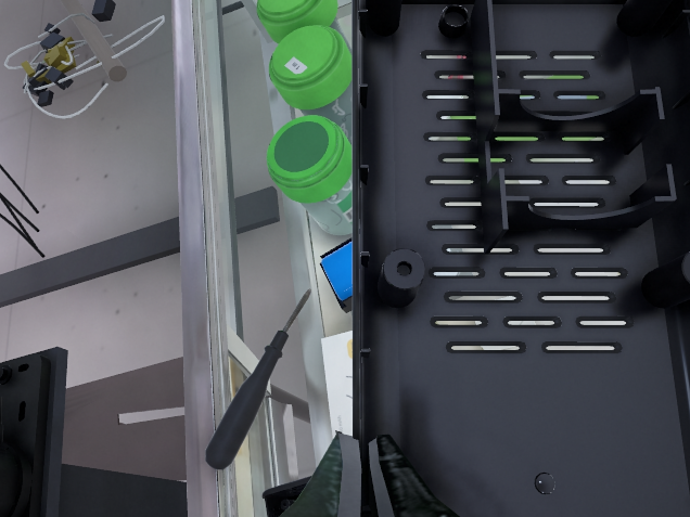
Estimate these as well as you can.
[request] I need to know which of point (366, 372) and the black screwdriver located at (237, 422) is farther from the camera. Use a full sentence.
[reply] Of point (366, 372) and the black screwdriver located at (237, 422), the one farther from the camera is the black screwdriver located at (237, 422).
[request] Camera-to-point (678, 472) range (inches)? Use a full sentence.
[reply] Along the camera's viewing axis, point (678, 472) is 5.5 inches out.
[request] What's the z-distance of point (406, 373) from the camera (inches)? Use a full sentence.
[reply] The picture puts point (406, 373) at a depth of 5.7 inches.
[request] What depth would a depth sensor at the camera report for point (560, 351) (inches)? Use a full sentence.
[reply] Point (560, 351) lies at roughly 5.8 inches from the camera.
